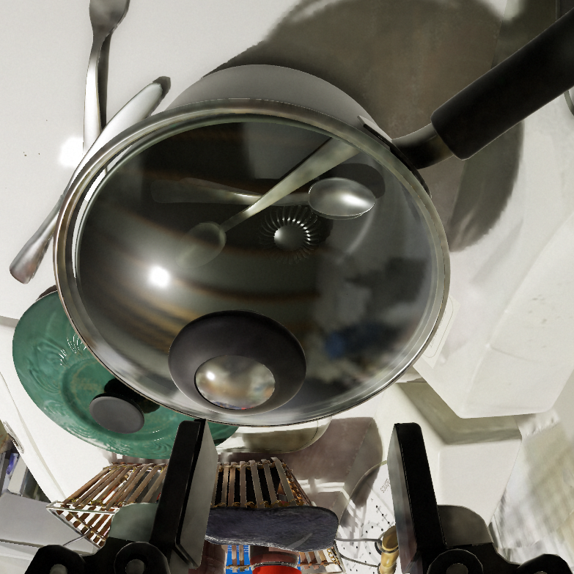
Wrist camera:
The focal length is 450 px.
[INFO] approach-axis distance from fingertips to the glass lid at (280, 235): 6.8 centimeters
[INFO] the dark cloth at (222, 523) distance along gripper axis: 9.6 centimeters
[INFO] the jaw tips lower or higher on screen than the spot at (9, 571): Higher
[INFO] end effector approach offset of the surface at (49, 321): 17.4 centimeters
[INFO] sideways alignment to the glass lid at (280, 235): Left: 0.9 centimeters
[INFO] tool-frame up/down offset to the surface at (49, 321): Down: 12.9 centimeters
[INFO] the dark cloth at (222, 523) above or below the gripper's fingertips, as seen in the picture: Below
